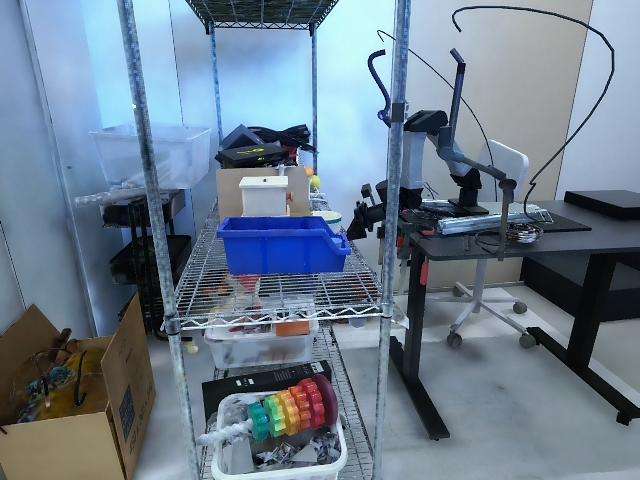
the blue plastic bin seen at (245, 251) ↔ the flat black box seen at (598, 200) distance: 4.7ft
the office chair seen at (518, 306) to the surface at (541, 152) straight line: 3.1ft
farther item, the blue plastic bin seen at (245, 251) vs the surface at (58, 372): The surface at (58, 372)
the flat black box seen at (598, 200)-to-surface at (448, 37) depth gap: 1.8ft
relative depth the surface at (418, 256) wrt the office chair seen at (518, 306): -2.7ft
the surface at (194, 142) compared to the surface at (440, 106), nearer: The surface at (194, 142)
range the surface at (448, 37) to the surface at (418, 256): 4.5ft
